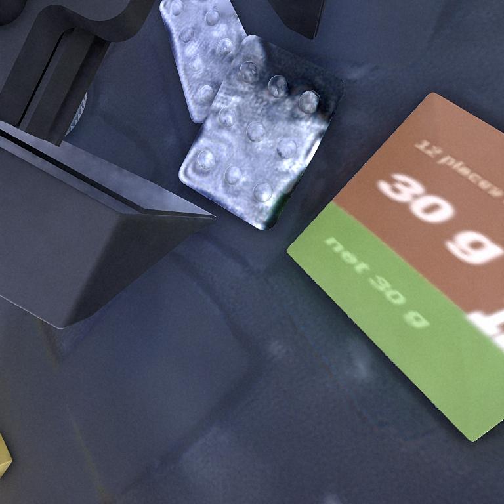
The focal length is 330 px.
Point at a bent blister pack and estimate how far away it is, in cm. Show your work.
Pixel: (277, 142)
Edge pixels: (224, 208), (298, 56)
Apparent size = √((298 - 224)² + (208 - 56)²) = 169 px
True size ≈ 6.5 cm
Depth = focal length · true size / apparent size = 330 · 6.5 / 169 = 12.7 cm
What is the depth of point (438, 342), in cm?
9.7
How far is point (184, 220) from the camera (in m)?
0.08
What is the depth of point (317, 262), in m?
0.12
